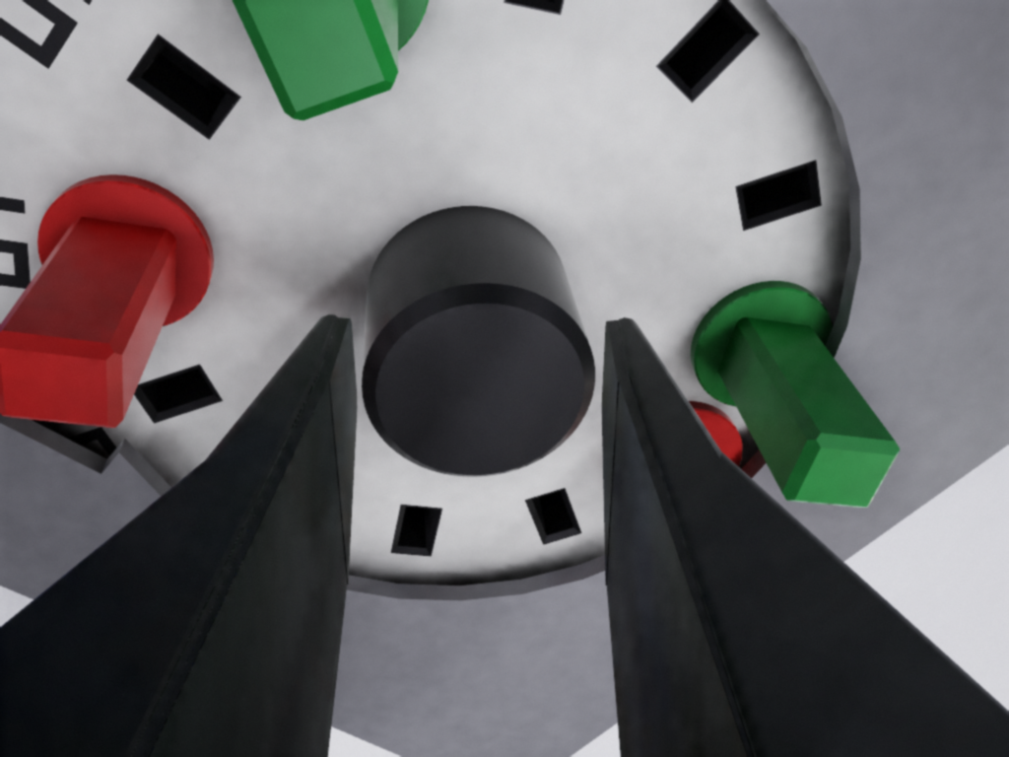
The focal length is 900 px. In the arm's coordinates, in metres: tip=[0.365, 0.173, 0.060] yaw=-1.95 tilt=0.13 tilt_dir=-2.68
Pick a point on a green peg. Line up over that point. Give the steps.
Green peg: at (752, 356)
Spot straight below the gripper: (468, 320)
Offset right in the image ≈ 0.048 m
Offset up in the image ≈ -0.018 m
Image right, in the arm's axes = (cos(yaw), sin(yaw)) = (cos(-1.95), sin(-1.95)) = (-0.370, -0.929)
Image up, in the arm's axes = (-sin(yaw), cos(yaw)) = (0.929, -0.370)
Move = offset right * image right + offset up * image up = 0.048 * (-0.370, -0.929) + (-0.018) * (0.929, -0.370) = (-0.034, -0.038) m
Goal = tip + move = (0.365, 0.173) + (-0.034, -0.038) = (0.331, 0.135) m
Distance to move = sqrt((-0.034)^2 + (-0.038)^2) = 0.051 m
Lined up already (within 0.02 m)? 0.051 >= 0.02, so no
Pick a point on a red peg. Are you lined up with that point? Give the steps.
Red peg: at (98, 309)
Spot straight below the gripper: (468, 320)
Offset right in the image ≈ -0.047 m
Offset up in the image ≈ 0.005 m
Image right, in the arm's axes = (cos(yaw), sin(yaw)) = (cos(-1.95), sin(-1.95)) = (-0.370, -0.929)
Image up, in the arm's axes = (-sin(yaw), cos(yaw)) = (0.929, -0.370)
Move = offset right * image right + offset up * image up = -0.047 * (-0.370, -0.929) + 0.005 * (0.929, -0.370) = (0.022, 0.042) m
Goal = tip + move = (0.365, 0.173) + (0.022, 0.042) = (0.387, 0.215) m
Distance to move = sqrt(0.022^2 + 0.042^2) = 0.047 m
Lined up (within 0.02 m)? 0.047 >= 0.02, so no
